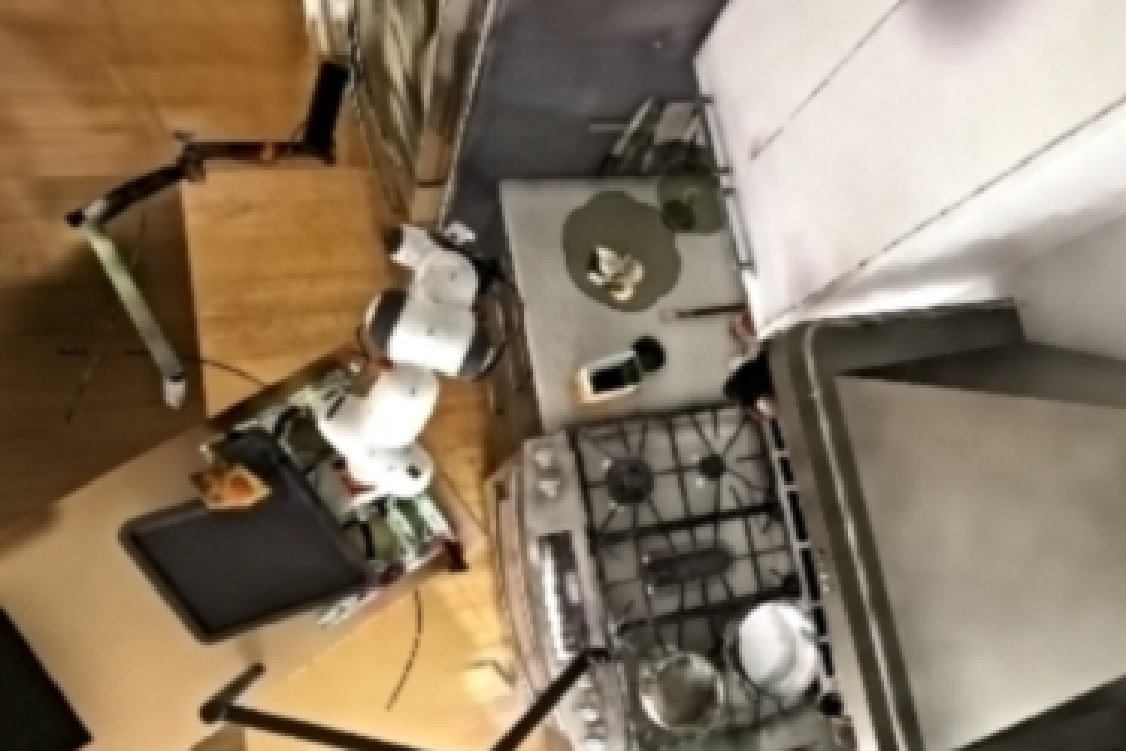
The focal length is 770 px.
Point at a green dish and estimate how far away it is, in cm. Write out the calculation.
Position in the image: (582, 240)
Edge pixels: (579, 209), (663, 293)
Apparent size = sqrt((663 - 579)**2 + (293 - 209)**2) = 119 px
Real size ~ 29.5 cm
Distance from the camera = focal length * real size / apparent size = 770 * 29.5 / 119 = 190.9 cm
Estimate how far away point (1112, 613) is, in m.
0.958
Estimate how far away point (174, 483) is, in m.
1.768
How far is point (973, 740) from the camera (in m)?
1.070
